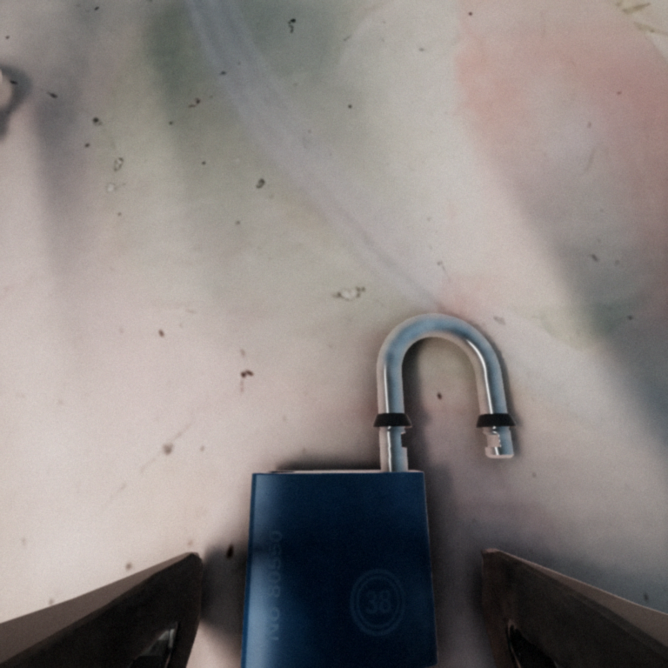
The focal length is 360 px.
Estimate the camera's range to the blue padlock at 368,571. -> Roughly 7.0cm
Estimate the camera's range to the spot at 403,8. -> Roughly 13.8cm
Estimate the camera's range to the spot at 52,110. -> Roughly 12.7cm
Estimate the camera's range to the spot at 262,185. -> Roughly 11.5cm
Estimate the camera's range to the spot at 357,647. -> Roughly 6.6cm
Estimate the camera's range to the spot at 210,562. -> Roughly 8.4cm
